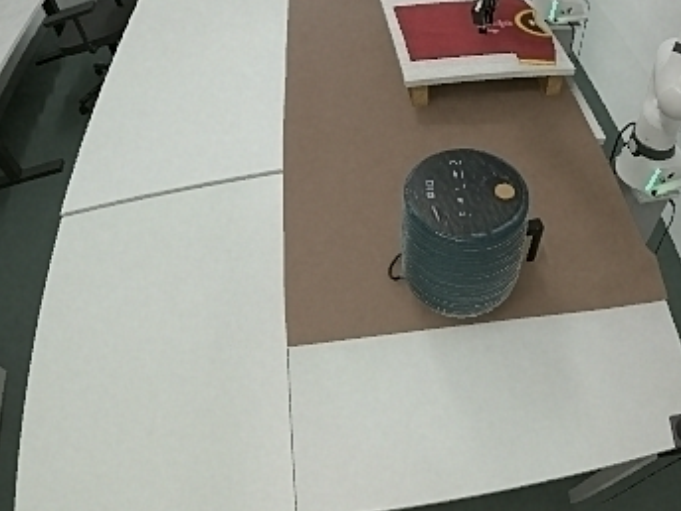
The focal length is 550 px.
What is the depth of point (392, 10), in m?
1.434
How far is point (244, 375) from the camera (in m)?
1.043
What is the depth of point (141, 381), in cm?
105.0
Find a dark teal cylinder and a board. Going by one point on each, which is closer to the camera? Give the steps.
Dark teal cylinder: pixel (480, 226), depth ≈ 84.3 cm
Board: pixel (497, 70), depth ≈ 127.2 cm
Comparison: 84.3 < 127.2
Answer: dark teal cylinder
